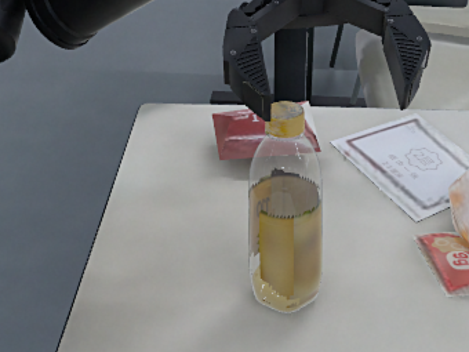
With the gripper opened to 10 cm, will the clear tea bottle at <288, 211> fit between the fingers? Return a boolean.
True
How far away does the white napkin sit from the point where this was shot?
Approx. 93.8 cm
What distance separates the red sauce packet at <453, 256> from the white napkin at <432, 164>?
Approx. 17.1 cm
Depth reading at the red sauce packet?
Approx. 78.9 cm
